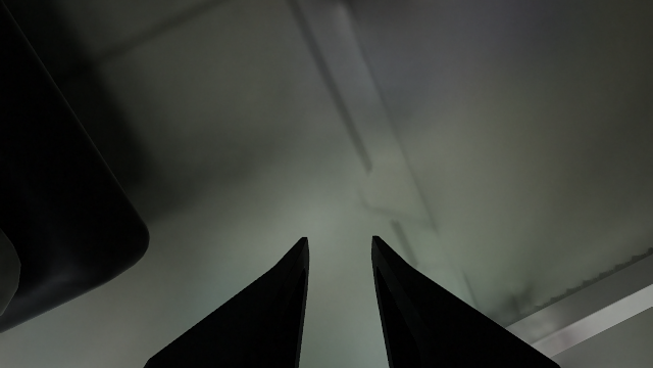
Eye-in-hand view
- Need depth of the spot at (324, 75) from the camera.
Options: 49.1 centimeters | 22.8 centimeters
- 22.8 centimeters
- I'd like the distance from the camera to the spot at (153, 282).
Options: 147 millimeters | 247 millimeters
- 247 millimeters
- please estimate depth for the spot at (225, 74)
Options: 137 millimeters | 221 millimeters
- 221 millimeters
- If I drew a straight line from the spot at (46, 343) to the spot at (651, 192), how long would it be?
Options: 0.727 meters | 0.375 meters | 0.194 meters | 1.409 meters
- 0.727 meters
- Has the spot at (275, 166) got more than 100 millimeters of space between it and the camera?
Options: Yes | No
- Yes
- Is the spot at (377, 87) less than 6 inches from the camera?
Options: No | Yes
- No
